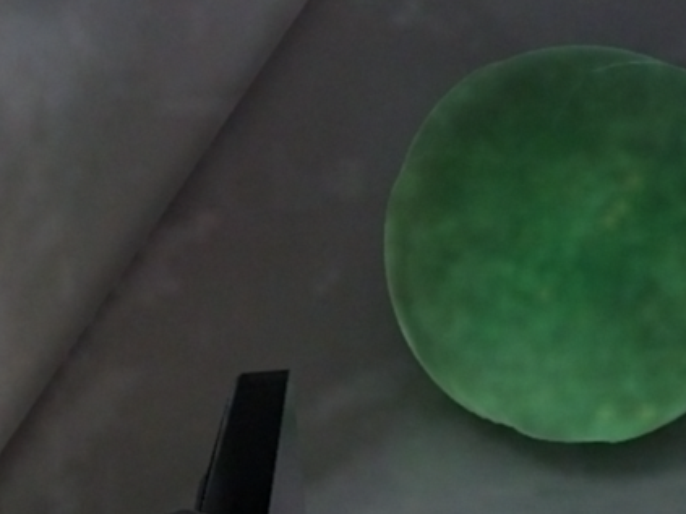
Input: Which is closer to where the photo was taken from, the surface at 565,13 or the surface at 552,430?
Output: The surface at 552,430.
Input: Has the surface at 454,208 got more than 100 millimetres of space between it and the camera? Return a boolean.
Output: True
Input: Check which of the surface at 594,269 and the surface at 86,376 is farther from the camera.
Output: The surface at 86,376.
